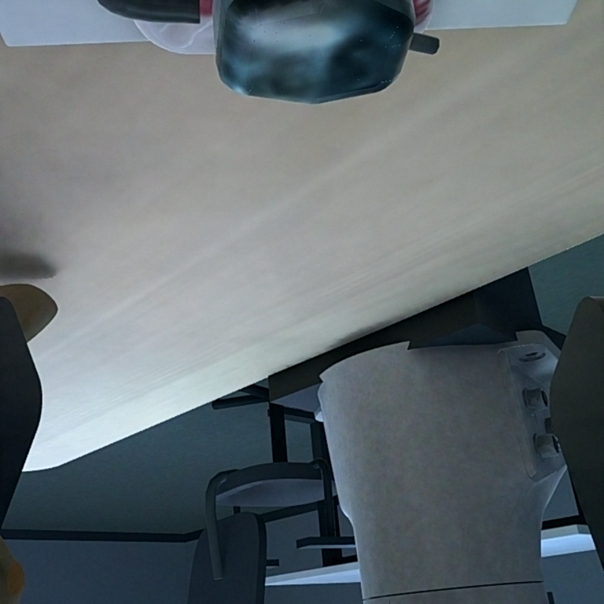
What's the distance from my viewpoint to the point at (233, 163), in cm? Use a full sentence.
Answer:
From the lens, the point at (233, 163) is about 27.3 centimeters away.
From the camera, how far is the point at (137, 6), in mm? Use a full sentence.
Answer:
From the viewpoint of this photo, the point at (137, 6) is 119 millimeters away.
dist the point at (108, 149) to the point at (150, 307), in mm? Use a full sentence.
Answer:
The vector from the point at (108, 149) to the point at (150, 307) has a length of 138 millimeters.
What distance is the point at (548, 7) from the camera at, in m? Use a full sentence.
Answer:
In this image, the depth of the point at (548, 7) is roughly 0.156 meters.
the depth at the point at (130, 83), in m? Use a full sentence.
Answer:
The camera is separated from the point at (130, 83) by 0.230 meters.
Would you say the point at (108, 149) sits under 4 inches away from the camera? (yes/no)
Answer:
No
